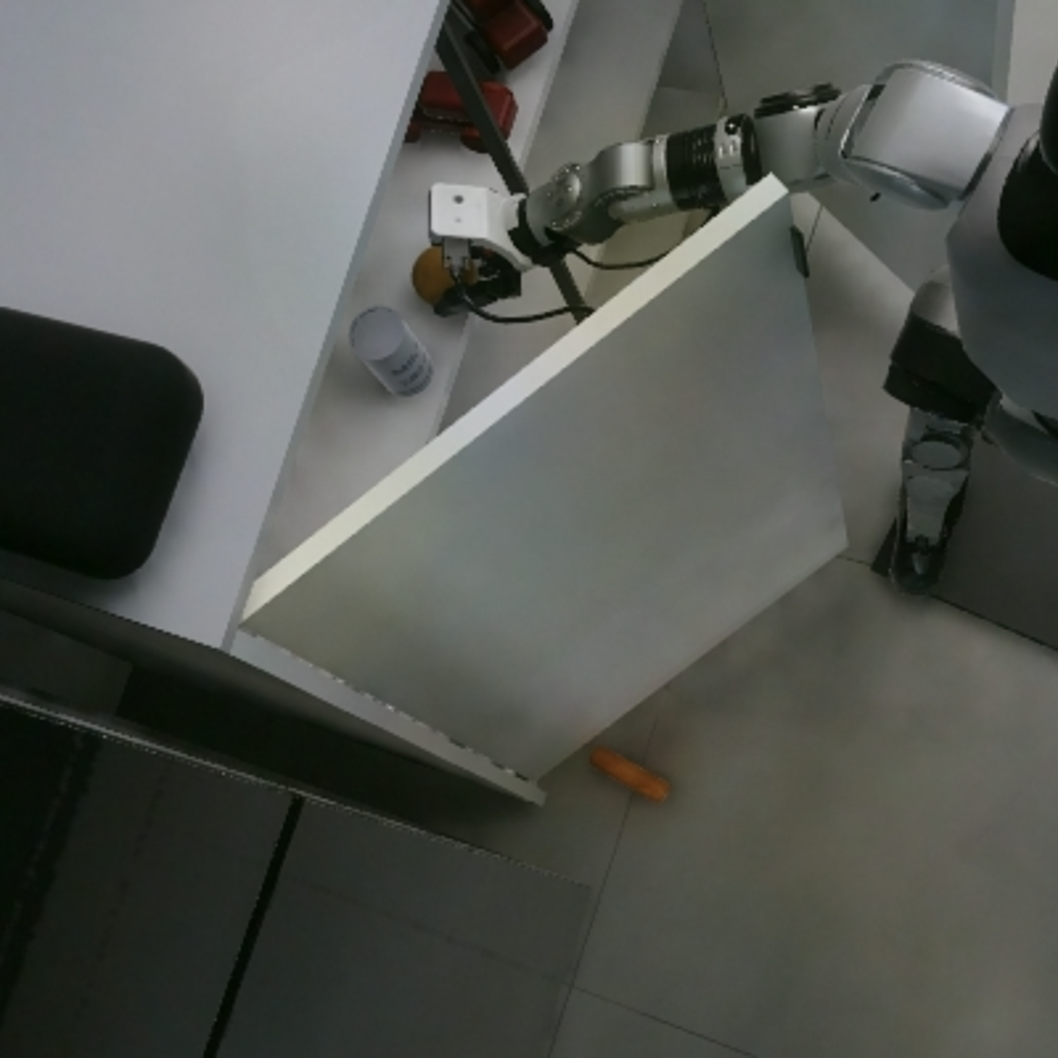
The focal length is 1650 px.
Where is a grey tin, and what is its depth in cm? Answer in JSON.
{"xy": [411, 363], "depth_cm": 142.5}
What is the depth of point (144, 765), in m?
0.830
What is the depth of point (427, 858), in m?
1.324
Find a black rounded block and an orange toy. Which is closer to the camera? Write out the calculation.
Black rounded block: at (11, 445), depth ≈ 111.5 cm
Orange toy: at (641, 784), depth ≈ 201.5 cm
Compare the depths: 111.5 < 201.5
Closer to the camera: black rounded block
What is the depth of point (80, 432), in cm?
109.9
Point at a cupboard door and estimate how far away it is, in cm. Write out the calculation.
Pixel: (525, 559)
Opposite edges: (378, 700), (816, 353)
Apparent span = √((816 − 378)² + (700 − 353)²) = 559 px
Actual span ≈ 46.8 cm
Distance = focal length × actual span / apparent span = 1650 × 46.8 / 559 = 138.1 cm
